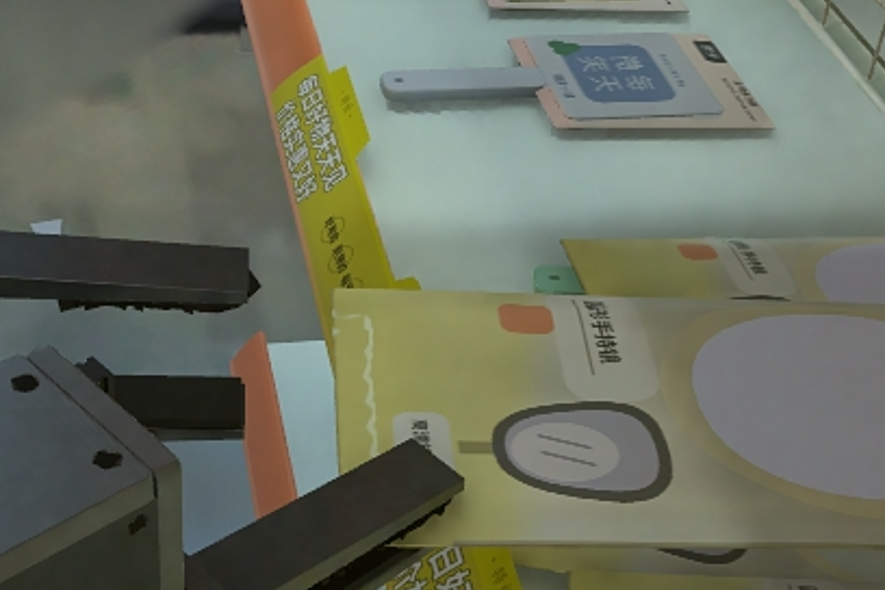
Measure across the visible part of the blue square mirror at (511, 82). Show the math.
Real span ≈ 19.5 cm
Endpoints: (380, 84), (741, 79)
Span in pixels = √((741 - 380)² + (84 - 79)²) = 361 px
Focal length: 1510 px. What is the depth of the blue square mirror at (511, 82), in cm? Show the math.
Distance from the camera = focal length × real span / span in pixels = 1510 × 19.5 / 361 = 81.6 cm
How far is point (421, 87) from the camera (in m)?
0.761
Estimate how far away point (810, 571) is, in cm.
51.5
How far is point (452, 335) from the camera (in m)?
0.437
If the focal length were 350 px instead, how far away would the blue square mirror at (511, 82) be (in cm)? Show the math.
Distance from the camera = focal length × real span / span in pixels = 350 × 19.5 / 361 = 18.9 cm
